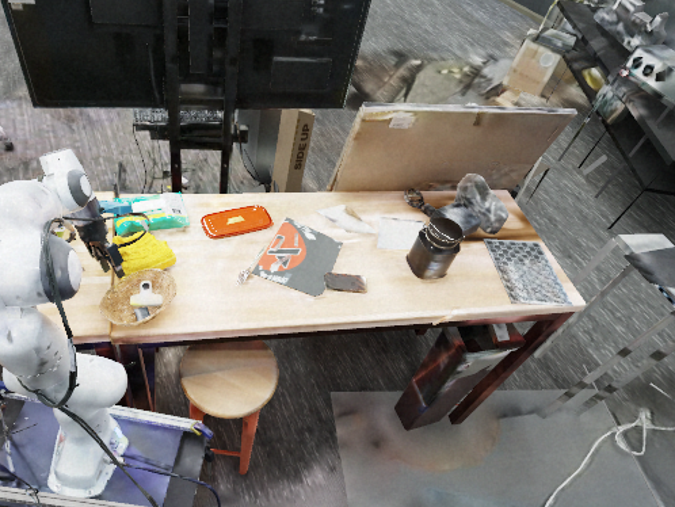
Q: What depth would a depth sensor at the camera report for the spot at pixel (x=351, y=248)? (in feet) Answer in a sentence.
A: From where the picture was taken, the spot at pixel (x=351, y=248) is about 5.4 feet away.
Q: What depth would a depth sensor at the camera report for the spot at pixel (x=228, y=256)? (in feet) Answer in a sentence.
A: From where the picture was taken, the spot at pixel (x=228, y=256) is about 4.9 feet away.
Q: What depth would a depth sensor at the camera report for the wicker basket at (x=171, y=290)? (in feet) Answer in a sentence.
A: From where the picture was taken, the wicker basket at (x=171, y=290) is about 4.3 feet away.
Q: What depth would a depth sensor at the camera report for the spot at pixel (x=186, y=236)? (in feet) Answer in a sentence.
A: From where the picture was taken, the spot at pixel (x=186, y=236) is about 5.0 feet away.
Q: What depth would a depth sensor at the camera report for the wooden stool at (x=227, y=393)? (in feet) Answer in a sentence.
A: From where the picture was taken, the wooden stool at (x=227, y=393) is about 4.9 feet away.
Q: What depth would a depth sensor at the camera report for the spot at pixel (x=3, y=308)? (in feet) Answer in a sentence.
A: From where the picture was taken, the spot at pixel (x=3, y=308) is about 2.2 feet away.
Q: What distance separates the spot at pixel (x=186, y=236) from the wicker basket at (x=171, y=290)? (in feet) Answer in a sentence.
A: Between the spot at pixel (x=186, y=236) and the wicker basket at (x=171, y=290), the distance is 0.9 feet.
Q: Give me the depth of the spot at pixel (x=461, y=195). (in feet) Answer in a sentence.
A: Relative to the camera, the spot at pixel (x=461, y=195) sits at a depth of 6.1 feet.
